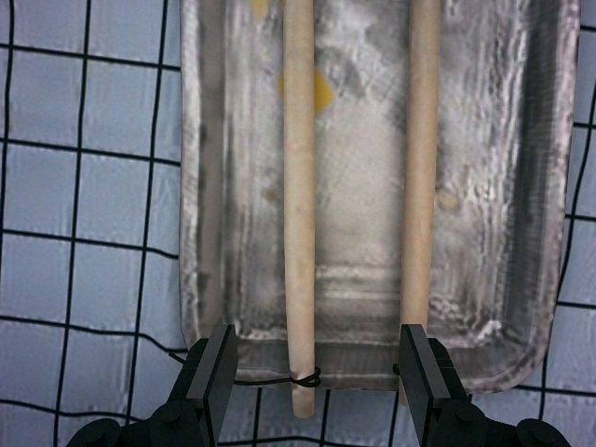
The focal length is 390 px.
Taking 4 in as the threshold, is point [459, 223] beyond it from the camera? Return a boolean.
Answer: True
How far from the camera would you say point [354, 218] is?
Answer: It's about 20.3 cm away.
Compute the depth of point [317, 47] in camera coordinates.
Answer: Estimated at 19.6 cm.
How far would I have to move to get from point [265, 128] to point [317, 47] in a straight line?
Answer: That's roughly 4.8 cm.
